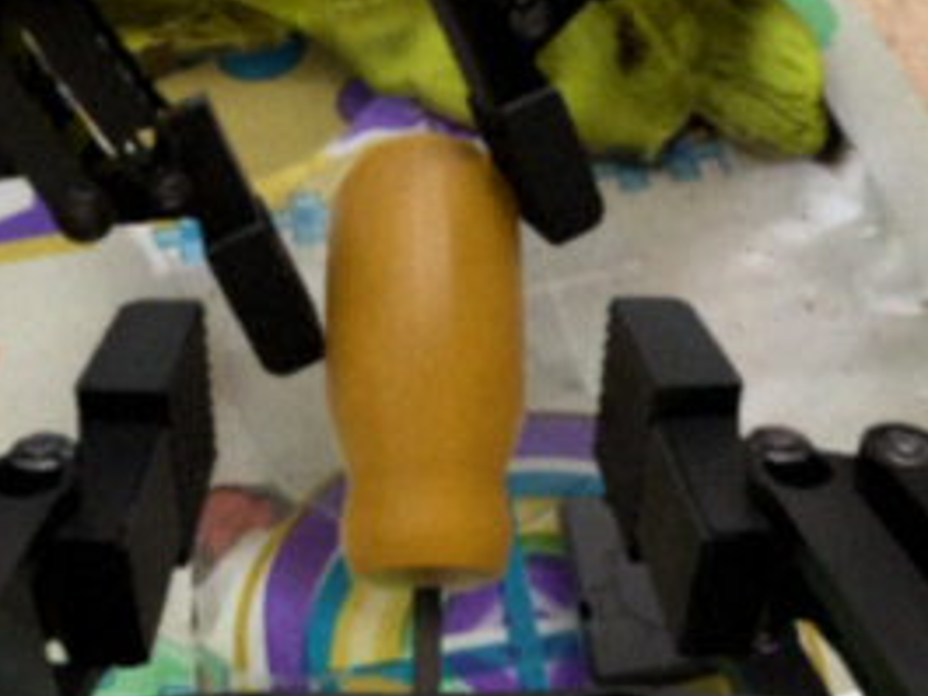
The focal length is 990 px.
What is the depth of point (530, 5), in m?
0.111
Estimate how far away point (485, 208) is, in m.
0.116
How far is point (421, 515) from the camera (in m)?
0.099
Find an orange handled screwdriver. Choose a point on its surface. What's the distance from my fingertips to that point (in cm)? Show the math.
Where the fingertips would meet: pixel (407, 400), depth ≈ 9.2 cm
Orange handled screwdriver: pixel (397, 260), depth ≈ 11.1 cm
Forward = object depth - fingertip depth = 11.1 - 9.2 = 1.9 cm
Right of the fingertips ≈ -0.1 cm
Down from the fingertips ≈ -1.3 cm
Distance = √(forward² + right² + down²) = √(1.9² + (-0.1)² + (-1.3)²) = 2.3 cm
